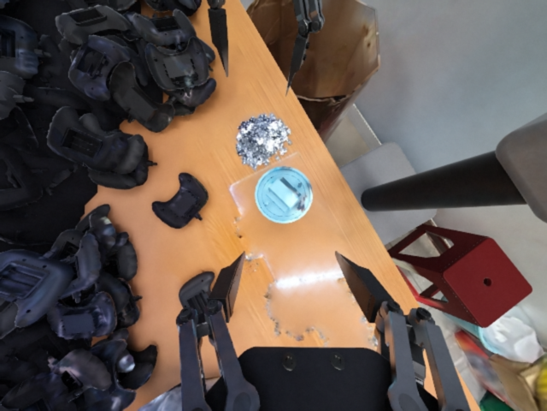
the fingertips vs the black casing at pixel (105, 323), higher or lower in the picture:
higher
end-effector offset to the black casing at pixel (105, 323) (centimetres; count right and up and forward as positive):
-35.7, -23.6, +9.4
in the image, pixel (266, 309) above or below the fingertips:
below
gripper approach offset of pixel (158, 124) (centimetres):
29.7
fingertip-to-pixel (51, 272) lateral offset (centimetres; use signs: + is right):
-39.4
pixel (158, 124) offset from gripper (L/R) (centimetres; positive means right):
-29.8
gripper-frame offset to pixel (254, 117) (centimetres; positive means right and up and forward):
-6.4, +17.3, +30.8
